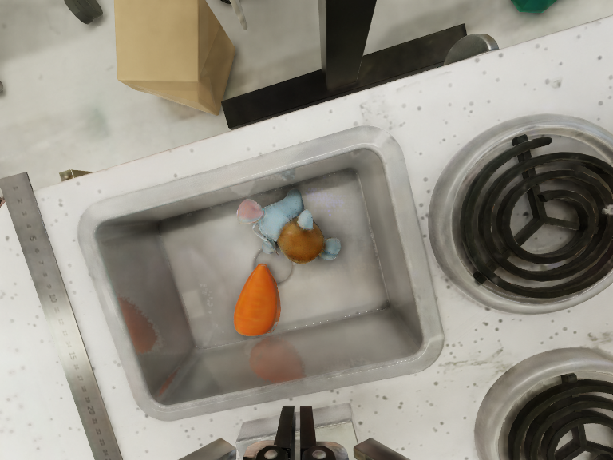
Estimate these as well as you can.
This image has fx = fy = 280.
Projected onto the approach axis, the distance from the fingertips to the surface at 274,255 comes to 13 cm.
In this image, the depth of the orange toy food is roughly 26 cm.
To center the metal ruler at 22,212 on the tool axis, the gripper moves 22 cm left and 12 cm up.
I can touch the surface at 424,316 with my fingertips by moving 9 cm right, 4 cm up and 6 cm forward.
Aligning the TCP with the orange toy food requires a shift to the left.
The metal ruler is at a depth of 22 cm.
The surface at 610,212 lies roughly 22 cm from the fingertips.
